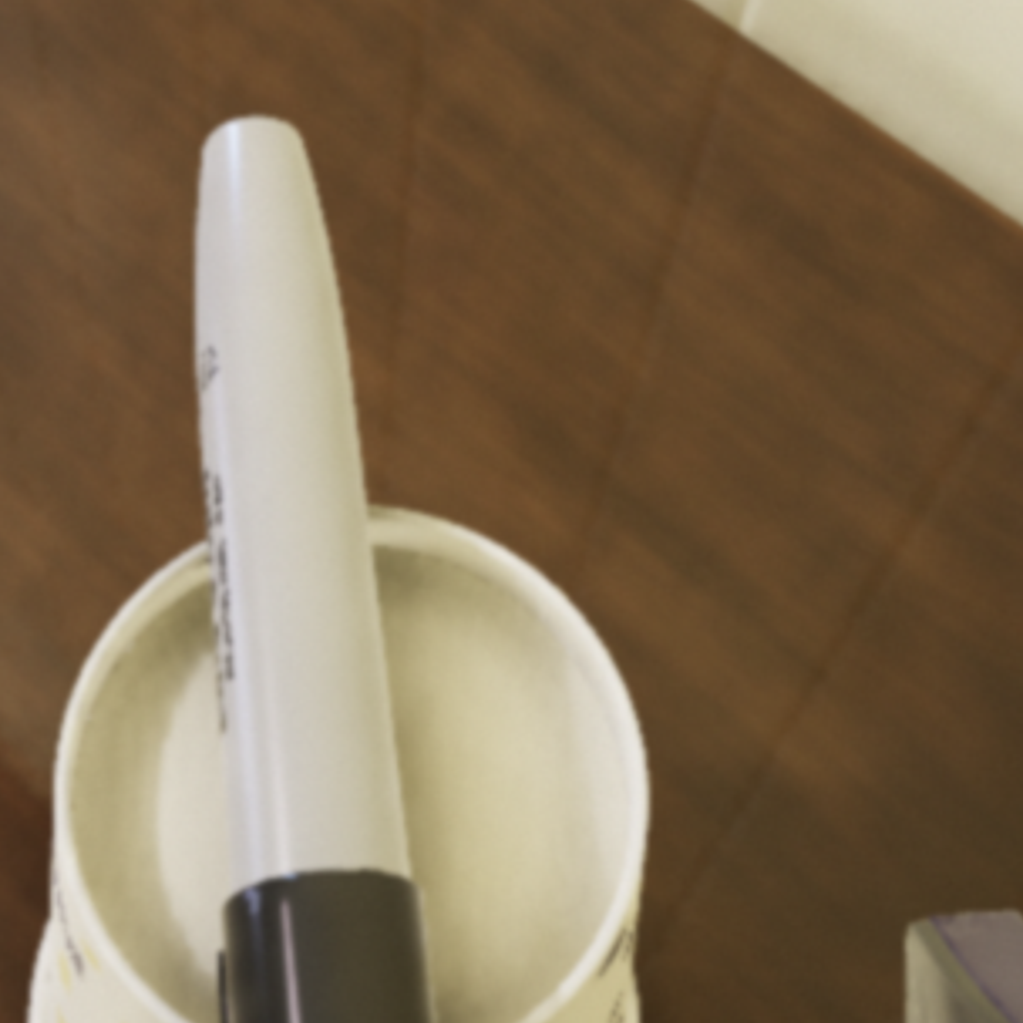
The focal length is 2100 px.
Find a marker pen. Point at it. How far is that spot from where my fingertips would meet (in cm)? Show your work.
Where the fingertips would meet: at (290, 974), depth ~ 16.0 cm
Marker pen: at (297, 745), depth ~ 19.3 cm
Ahead = object depth - fingertip depth = 19.3 - 16.0 = 3.3 cm
Right of the fingertips ~ 0.1 cm
Down from the fingertips ~ -0.9 cm
Distance = sqrt(ahead**2 + right**2 + down**2) = sqrt(3.3**2 + 0.1**2 + (-0.9)**2) = 3.4 cm
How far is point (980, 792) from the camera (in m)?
0.321
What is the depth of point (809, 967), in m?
0.307
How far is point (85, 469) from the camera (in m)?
0.349
